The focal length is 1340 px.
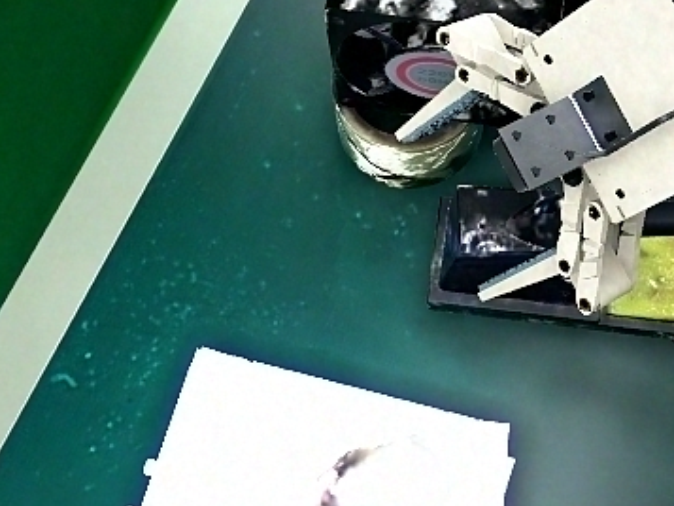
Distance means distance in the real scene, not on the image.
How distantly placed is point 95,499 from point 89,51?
1.012 ft

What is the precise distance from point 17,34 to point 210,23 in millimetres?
140

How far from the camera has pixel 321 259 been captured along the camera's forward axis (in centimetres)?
83.1

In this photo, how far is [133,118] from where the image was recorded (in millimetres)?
871

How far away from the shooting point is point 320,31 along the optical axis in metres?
0.882

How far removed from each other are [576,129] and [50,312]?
0.414 m

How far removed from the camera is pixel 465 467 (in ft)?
2.476

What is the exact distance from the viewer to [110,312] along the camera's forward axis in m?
0.830

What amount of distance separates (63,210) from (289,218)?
146 millimetres

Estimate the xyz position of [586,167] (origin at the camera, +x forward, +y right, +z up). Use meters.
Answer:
(0.545, 0.101, 0.035)

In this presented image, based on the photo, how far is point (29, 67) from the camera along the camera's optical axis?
35.91 inches

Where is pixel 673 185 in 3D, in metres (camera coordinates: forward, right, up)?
(0.517, 0.129, 0.026)

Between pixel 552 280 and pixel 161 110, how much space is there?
11.00 inches

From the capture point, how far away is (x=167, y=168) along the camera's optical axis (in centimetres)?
85.8

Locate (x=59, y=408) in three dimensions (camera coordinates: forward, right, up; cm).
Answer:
(81.3, -16.8, -9.4)

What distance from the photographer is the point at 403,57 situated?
0.719 metres

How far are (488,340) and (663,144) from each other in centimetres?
31.0

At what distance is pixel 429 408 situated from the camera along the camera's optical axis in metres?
0.771
